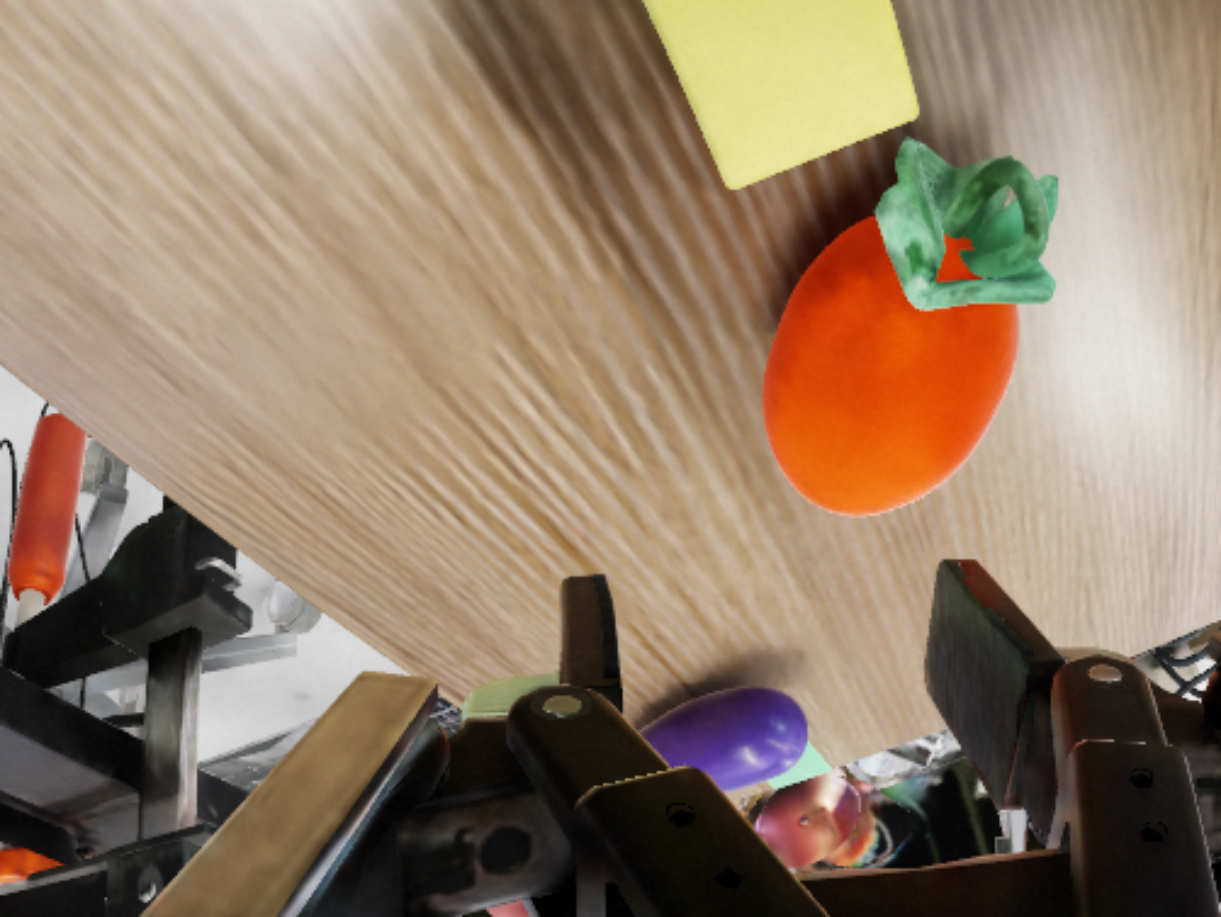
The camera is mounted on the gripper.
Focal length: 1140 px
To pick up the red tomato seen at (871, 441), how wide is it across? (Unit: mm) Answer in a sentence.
From the image, the width of the red tomato seen at (871, 441) is estimated at 39mm.
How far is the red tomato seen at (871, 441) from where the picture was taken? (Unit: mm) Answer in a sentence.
Along the camera's viewing axis, the red tomato seen at (871, 441) is 179mm out.
